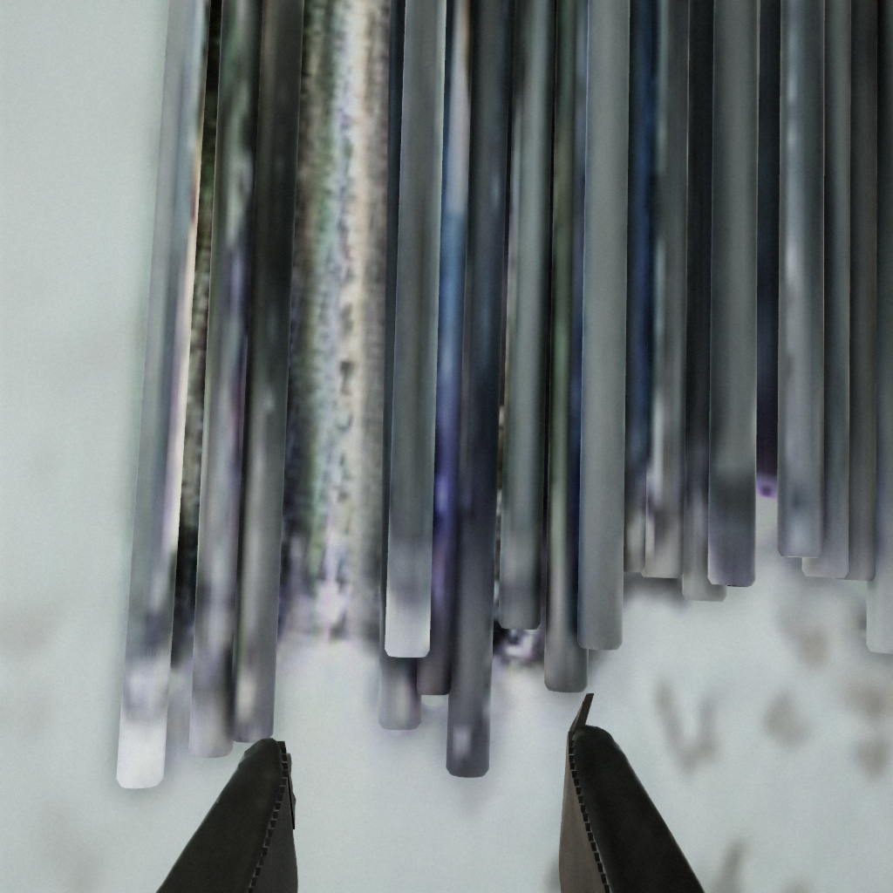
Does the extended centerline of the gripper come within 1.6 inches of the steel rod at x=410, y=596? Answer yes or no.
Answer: yes
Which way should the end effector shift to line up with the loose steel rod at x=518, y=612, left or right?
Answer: From what I can see, right.
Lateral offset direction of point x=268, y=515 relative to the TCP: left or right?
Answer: Left, no doubt.
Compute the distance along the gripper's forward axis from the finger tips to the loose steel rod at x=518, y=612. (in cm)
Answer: Estimated 4.8 centimetres.
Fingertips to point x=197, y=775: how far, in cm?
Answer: 6.7 centimetres in a straight line.
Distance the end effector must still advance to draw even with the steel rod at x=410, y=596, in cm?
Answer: About 4.4 centimetres.
